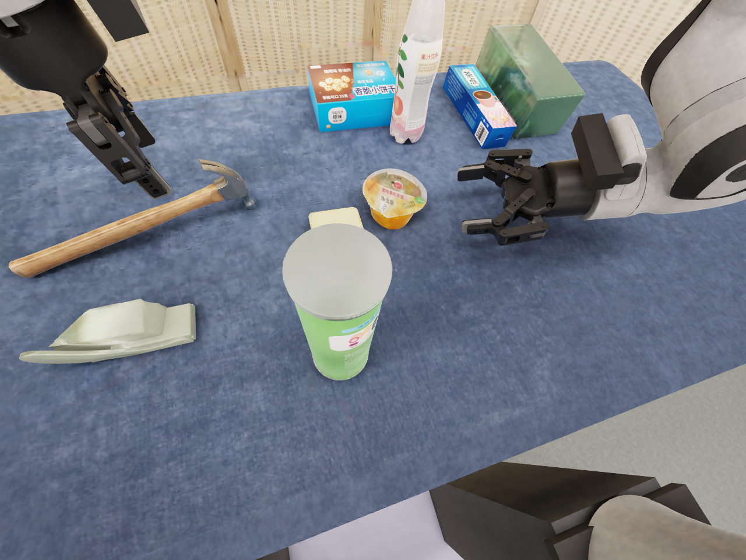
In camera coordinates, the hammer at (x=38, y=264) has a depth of thirty-seven centimetres.
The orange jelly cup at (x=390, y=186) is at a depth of forty-seven centimetres.
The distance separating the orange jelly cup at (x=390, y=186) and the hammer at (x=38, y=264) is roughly forty-seven centimetres.
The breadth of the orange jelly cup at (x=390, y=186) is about nine centimetres.
